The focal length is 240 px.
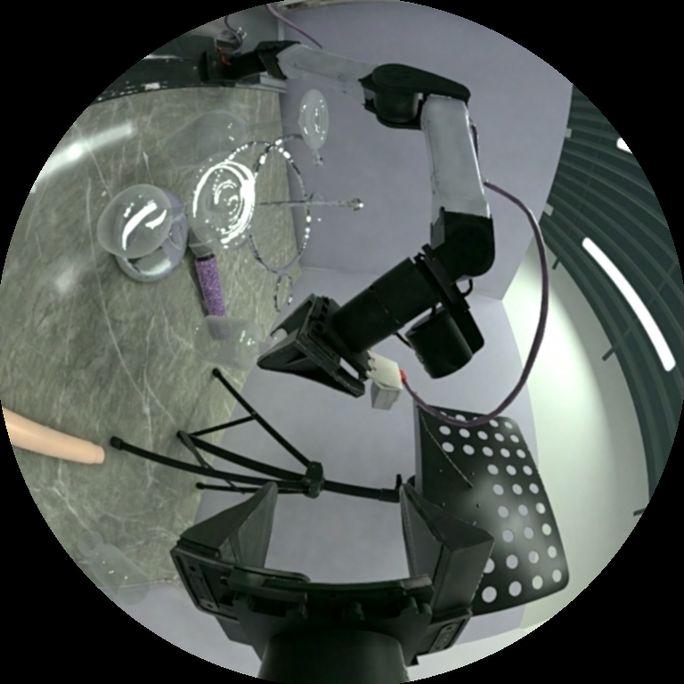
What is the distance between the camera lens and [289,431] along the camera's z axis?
21.72 inches

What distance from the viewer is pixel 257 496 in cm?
11.3

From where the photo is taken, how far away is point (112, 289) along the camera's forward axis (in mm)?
209

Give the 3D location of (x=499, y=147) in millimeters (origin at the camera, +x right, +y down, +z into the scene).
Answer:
(463, -573, 425)

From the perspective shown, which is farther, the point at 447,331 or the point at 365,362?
the point at 365,362

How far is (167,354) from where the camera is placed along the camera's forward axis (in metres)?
0.339

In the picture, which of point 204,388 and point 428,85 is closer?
point 428,85

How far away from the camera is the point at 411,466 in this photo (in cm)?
49.1

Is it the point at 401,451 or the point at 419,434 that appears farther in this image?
the point at 401,451

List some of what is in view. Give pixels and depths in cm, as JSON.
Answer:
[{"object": "purple rhinestone microphone", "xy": [215, 296], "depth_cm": 40.4}, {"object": "clear wine glass", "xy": [223, 344], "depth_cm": 26.4}, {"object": "peach coloured microphone", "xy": [96, 456], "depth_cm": 16.4}, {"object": "black music stand", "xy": [462, 481], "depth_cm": 29.2}, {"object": "silver stand", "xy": [357, 206], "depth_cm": 20.4}]

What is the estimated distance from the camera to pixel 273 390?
0.624 metres

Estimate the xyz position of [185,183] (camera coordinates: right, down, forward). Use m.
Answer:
(-0.268, -0.271, 0.283)

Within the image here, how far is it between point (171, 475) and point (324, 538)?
0.344 metres

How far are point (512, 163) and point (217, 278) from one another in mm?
860

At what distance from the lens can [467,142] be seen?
0.178m

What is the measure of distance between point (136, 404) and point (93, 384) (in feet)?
0.302

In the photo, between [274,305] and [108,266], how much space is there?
0.812ft

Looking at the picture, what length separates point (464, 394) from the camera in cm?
60.0
